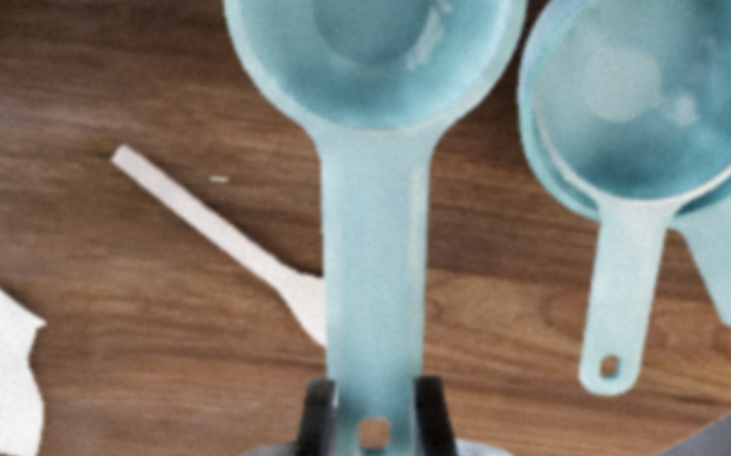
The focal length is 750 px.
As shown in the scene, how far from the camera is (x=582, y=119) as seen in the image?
0.281 meters

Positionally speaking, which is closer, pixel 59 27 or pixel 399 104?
pixel 399 104

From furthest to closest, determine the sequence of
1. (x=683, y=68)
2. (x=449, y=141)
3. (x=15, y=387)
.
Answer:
(x=15, y=387), (x=449, y=141), (x=683, y=68)

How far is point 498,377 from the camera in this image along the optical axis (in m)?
0.384

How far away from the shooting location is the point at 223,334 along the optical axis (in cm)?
37.0

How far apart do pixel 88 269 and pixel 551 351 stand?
0.225m

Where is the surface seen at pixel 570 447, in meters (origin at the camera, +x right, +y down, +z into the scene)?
(0.112, 0.119, 0.413)

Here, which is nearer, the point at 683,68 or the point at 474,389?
the point at 683,68

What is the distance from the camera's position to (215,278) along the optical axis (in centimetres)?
35.1

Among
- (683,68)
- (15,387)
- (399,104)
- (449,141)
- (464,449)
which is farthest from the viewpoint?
(15,387)

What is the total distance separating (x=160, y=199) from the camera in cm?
32.0

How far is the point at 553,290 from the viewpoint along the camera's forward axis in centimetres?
35.3

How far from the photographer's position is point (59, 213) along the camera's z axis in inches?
13.06

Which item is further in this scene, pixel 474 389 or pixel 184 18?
pixel 474 389

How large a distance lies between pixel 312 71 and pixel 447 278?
7.34 inches

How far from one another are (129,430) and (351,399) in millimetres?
270

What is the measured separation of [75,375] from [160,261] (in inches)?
3.55

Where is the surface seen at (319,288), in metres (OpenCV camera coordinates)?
(-0.021, 0.027, 0.346)

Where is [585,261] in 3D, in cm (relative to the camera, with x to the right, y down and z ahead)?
(10.0, 1.5, 34.3)

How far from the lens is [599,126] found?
0.283 meters

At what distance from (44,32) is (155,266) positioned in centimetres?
11.4

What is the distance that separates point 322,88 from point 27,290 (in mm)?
239

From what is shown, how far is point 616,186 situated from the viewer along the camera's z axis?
0.890ft
